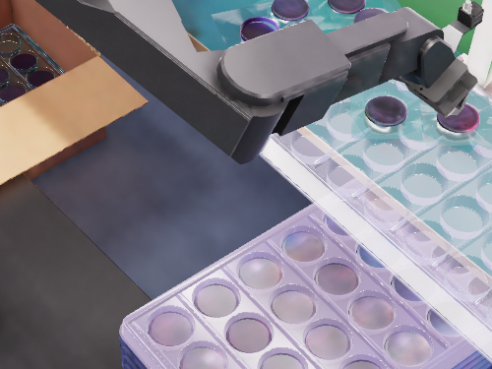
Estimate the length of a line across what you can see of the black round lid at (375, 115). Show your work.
Physical span ≈ 10.5 cm
Edge pixels: (350, 115), (420, 115)
Apparent span = 420 - 350 = 70 px
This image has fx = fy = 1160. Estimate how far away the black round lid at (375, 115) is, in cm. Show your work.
Distance from the camera = focal length × physical span / apparent span = 1160 × 10.5 / 70 = 174.0 cm
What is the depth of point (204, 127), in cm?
130.6
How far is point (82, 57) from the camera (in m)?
2.63
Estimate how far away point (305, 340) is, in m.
1.58
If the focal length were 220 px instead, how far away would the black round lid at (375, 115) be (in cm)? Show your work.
Distance from the camera = focal length × physical span / apparent span = 220 × 10.5 / 70 = 33.0 cm
